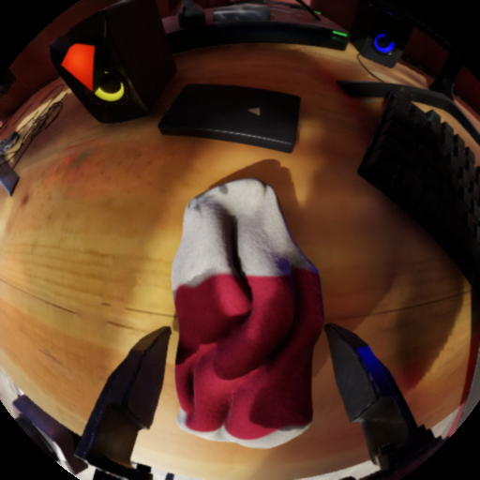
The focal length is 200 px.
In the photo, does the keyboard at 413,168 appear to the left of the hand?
No
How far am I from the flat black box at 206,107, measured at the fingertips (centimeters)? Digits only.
14.5
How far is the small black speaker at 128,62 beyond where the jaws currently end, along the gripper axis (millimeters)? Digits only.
45
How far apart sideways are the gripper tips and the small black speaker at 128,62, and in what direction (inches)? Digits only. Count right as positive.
-3.1
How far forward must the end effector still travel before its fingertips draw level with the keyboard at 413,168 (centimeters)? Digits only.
3.6
